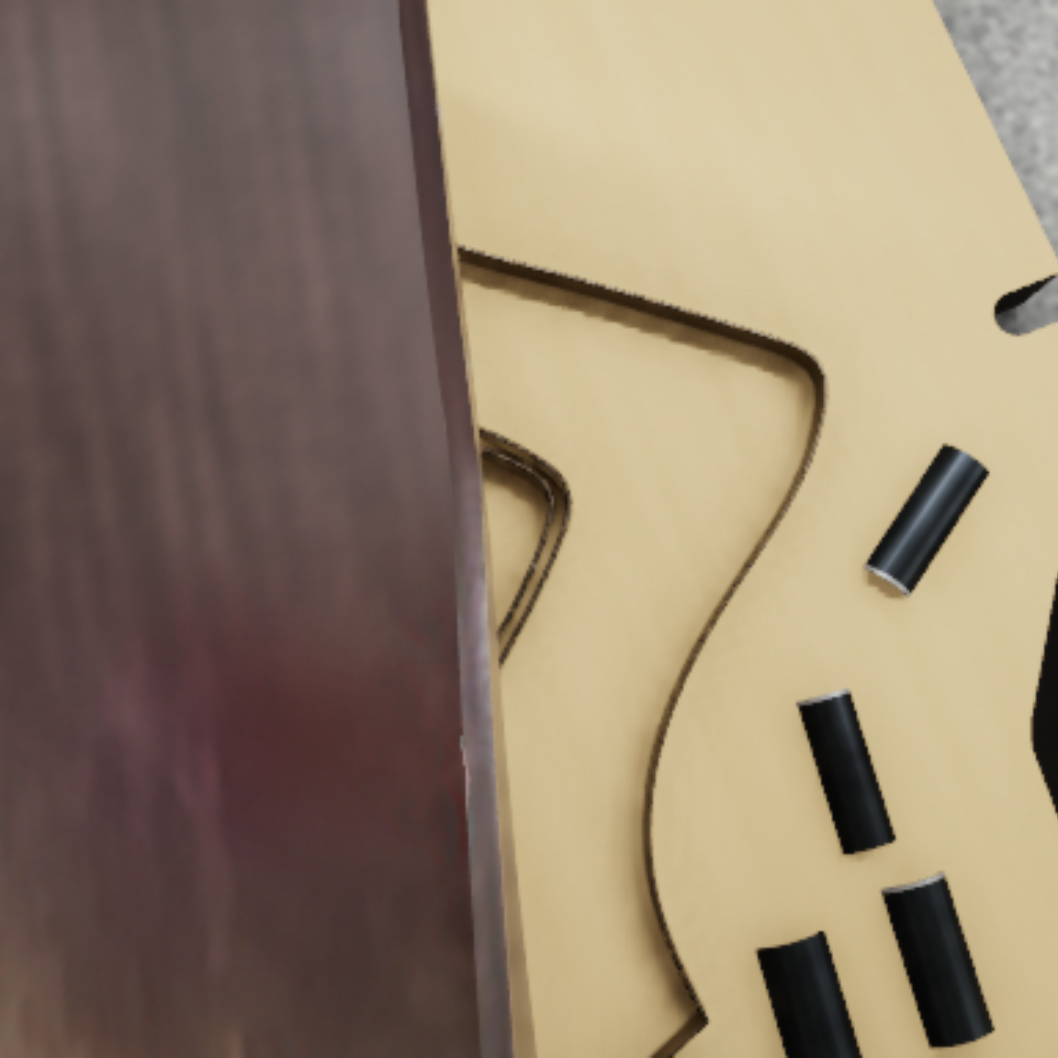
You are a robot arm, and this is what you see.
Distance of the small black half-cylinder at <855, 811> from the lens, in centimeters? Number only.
20.4
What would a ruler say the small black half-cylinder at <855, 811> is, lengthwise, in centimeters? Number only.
2.4
